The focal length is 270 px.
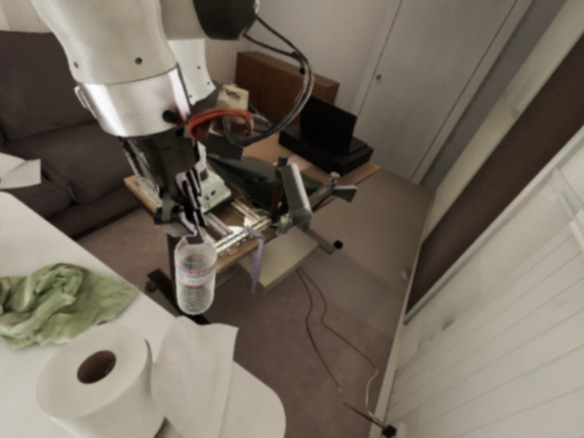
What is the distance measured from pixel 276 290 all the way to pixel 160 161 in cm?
156.0

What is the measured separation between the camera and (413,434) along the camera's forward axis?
1027 mm

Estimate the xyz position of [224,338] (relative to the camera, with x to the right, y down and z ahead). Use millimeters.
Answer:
(-173, 306, 704)

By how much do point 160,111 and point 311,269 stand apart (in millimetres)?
1783

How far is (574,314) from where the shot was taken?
0.635m

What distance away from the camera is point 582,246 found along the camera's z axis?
693mm

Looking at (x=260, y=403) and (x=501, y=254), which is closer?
(x=260, y=403)

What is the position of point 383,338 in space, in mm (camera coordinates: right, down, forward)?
(564, 731, 1662)

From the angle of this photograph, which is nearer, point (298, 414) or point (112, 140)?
point (298, 414)

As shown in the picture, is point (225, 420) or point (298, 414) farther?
point (298, 414)

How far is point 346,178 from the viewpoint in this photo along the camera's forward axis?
4.771 ft

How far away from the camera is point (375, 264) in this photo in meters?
2.133

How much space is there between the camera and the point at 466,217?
163.4 cm

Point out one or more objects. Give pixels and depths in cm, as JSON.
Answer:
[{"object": "white paper towel roll", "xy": [198, 355], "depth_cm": 62.3}, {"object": "green towel", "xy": [53, 315], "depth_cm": 64.3}]

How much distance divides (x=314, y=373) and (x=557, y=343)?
106.8cm

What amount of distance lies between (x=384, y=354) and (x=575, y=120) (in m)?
1.408

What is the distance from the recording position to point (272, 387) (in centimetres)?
133.0

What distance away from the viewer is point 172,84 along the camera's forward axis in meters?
0.249
